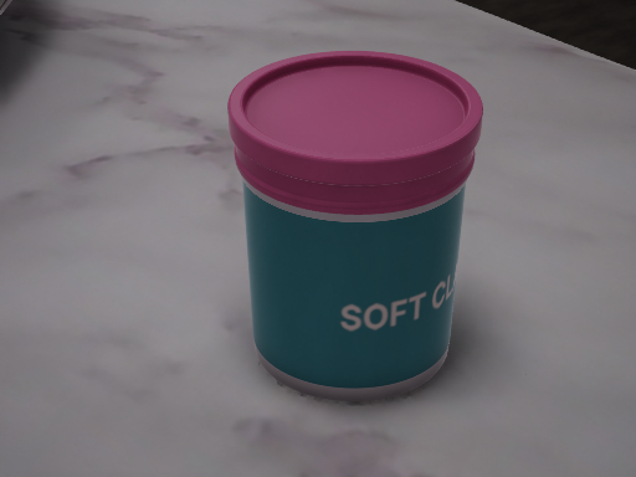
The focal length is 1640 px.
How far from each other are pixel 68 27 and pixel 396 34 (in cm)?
13.5

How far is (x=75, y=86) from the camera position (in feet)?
2.069

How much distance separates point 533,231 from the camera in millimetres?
536

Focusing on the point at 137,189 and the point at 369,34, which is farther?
the point at 369,34

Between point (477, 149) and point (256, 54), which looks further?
point (256, 54)

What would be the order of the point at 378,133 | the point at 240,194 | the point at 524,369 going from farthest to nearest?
the point at 240,194 → the point at 524,369 → the point at 378,133

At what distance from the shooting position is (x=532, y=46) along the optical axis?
0.666 m

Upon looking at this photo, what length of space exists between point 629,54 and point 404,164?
2.093m

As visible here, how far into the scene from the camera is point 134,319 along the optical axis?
1.605 feet

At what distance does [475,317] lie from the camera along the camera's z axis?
0.492 metres

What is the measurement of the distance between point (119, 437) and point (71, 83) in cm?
22.8

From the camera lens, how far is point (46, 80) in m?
0.635

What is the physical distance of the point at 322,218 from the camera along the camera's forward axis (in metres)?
0.421

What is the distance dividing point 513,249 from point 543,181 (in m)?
0.048

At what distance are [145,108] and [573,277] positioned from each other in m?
0.187

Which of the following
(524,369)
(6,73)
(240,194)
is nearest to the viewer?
(524,369)

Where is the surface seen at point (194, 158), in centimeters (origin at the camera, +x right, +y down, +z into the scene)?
(-4.4, -2.8, 57.9)

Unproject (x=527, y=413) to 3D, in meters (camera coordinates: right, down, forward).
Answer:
(0.057, 0.048, 0.450)

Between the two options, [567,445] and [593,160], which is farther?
[593,160]

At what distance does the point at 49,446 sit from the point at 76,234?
4.43 inches

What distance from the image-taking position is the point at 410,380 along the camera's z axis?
0.455 meters

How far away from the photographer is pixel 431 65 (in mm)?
458

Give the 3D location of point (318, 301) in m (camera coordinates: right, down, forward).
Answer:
(0.000, 0.017, 0.436)
